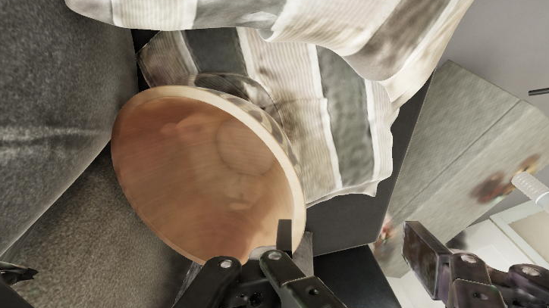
**What distance is there between point (262, 202) and the water bottle at (531, 190) in millimeters?**
1056mm

**How far does the camera sit from point (79, 135) in millimeters?**
333mm

**The water bottle at (531, 190) is how far from the camera in millimeters?**
1034mm

**For point (191, 7) and point (481, 181), whose distance to the camera is larger?**
point (481, 181)

**Estimate the distance from the camera to point (312, 231). Use millimeters.**
923mm

**Depth of point (312, 166) minus depth of point (277, 303) in millimeters?**
398mm

**What depth does the camera see point (262, 202) at in millimeters?**
521mm

